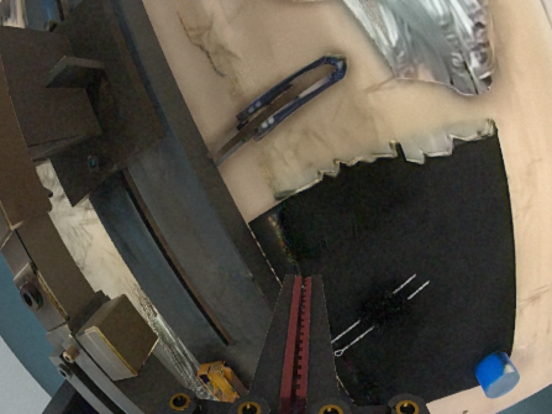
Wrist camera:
Find the depth of the finished brush at (384, 323).
1: 24 centimeters 2: 50 centimeters
=> 1
the depth at the blue thread snips at (343, 66)?
1: 40 centimeters 2: 84 centimeters 3: 19 centimeters
=> 3
how far apart the finished brush at (384, 323) and the short blue cylinder at (492, 370)
1: 4 centimeters 2: 8 centimeters 3: 16 centimeters
=> 3
Is the metal machine rail at (83, 354) more in the foreground than the short blue cylinder at (492, 370)?
1: Yes 2: No
=> 1
Report the point-to-point distance between the spot at (168, 152) and the blue thread snips at (343, 66).
1: 19 centimeters 2: 14 centimeters 3: 27 centimeters 4: 10 centimeters
=> 2
What's the range from the camera to the spot at (458, 366)?
1: 45 centimeters 2: 27 centimeters
=> 2
